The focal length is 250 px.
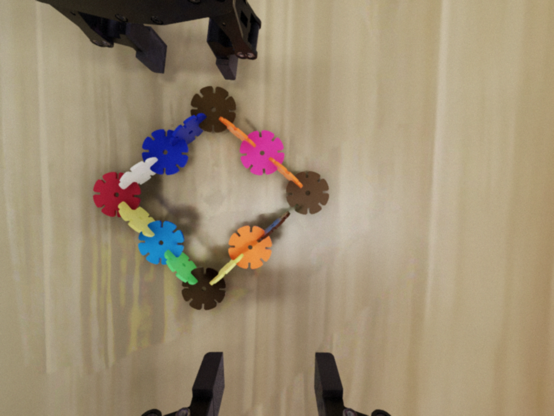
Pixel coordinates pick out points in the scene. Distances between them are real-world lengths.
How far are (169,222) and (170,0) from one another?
0.129 metres

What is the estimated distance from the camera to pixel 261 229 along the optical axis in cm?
18.2

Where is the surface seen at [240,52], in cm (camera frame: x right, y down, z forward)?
(-1.9, -8.0, 12.7)

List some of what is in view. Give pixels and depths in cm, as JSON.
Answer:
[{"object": "dark brown snowflake block", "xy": [209, 294], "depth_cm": 18.2}, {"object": "pink snowflake block", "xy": [270, 145], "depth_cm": 17.8}, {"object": "white connector", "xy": [143, 175], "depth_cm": 17.8}, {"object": "yellow connector", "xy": [231, 265], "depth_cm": 16.9}, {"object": "red snowflake block", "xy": [126, 195], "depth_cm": 17.5}]

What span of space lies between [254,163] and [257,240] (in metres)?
0.055

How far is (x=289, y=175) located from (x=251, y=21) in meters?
0.086

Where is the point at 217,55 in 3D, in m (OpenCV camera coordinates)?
(-0.033, -0.085, 0.137)

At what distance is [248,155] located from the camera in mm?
178

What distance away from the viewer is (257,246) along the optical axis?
182 millimetres

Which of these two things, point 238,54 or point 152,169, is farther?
point 152,169

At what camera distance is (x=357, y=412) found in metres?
0.085

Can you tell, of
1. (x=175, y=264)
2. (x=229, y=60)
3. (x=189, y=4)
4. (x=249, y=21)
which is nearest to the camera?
(x=189, y=4)

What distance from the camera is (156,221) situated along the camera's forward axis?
17.7cm

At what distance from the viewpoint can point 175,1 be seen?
9.3cm

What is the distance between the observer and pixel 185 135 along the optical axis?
17.4 centimetres

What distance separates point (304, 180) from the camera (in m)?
0.182

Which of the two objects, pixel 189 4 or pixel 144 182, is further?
pixel 144 182
